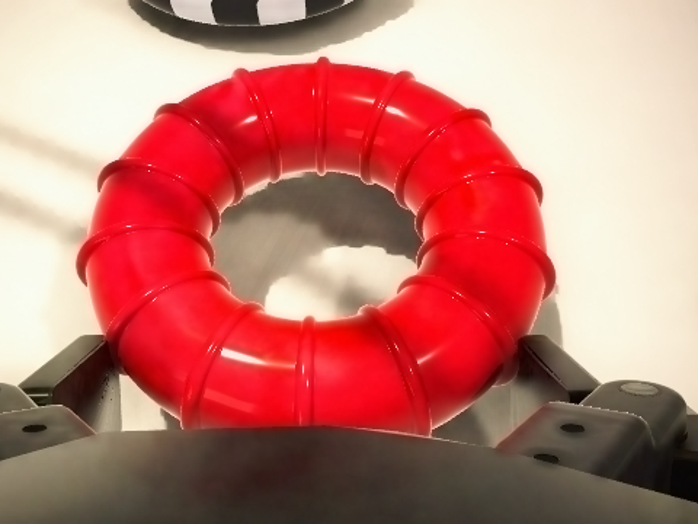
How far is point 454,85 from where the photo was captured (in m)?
0.231

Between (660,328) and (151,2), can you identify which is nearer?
(660,328)

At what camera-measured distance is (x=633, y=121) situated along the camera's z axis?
221 mm

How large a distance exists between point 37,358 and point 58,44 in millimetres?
111

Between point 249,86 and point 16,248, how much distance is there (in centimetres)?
7.8

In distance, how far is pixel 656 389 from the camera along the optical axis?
108mm

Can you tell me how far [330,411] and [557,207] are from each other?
0.098m

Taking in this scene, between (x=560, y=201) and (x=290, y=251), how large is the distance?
0.229 feet

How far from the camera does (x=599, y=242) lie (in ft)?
0.651

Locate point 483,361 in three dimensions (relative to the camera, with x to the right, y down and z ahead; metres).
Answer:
(0.024, 0.017, 0.142)

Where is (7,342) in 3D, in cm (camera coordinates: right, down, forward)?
(-8.0, 1.9, 18.7)

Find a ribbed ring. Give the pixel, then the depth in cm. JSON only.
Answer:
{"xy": [498, 259], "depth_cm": 14.8}

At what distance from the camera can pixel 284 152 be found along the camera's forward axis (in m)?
0.176

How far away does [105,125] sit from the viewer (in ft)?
0.742

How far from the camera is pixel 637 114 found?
223mm

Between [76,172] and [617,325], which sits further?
[76,172]

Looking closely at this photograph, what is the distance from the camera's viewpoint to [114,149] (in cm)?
22.1

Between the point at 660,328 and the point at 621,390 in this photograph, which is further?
the point at 660,328
